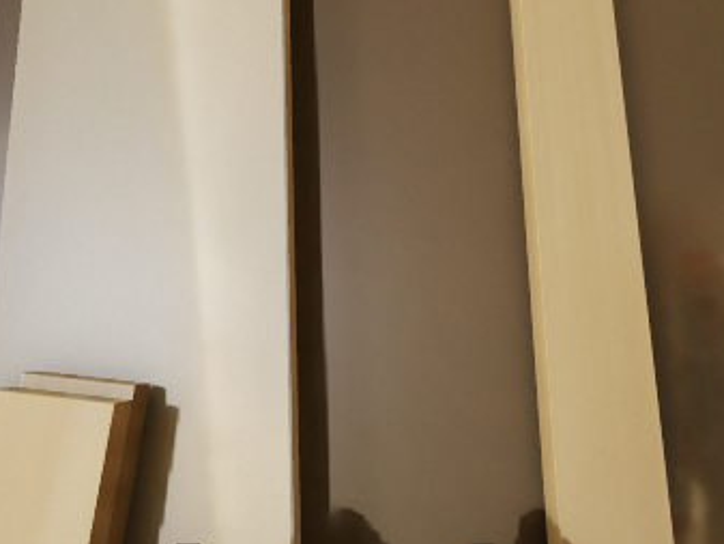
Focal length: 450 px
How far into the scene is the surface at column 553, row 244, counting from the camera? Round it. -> 0.15 metres
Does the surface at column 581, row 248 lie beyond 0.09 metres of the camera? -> Yep
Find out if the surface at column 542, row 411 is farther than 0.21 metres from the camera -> Nope
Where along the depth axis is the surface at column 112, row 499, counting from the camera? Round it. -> 0.11 metres
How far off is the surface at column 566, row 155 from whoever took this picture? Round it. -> 0.16 metres
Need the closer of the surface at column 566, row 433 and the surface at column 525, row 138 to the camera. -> The surface at column 566, row 433
